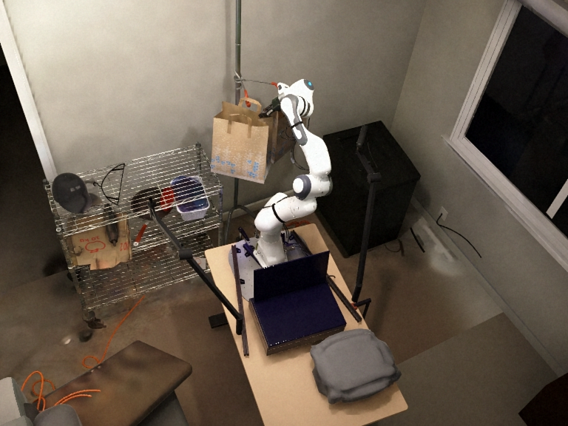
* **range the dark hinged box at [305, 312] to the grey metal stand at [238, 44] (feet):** 4.8
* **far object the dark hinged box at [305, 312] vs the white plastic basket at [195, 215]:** white plastic basket
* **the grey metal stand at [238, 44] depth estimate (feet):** 10.3
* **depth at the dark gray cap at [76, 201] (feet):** 10.2
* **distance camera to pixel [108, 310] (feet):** 12.8
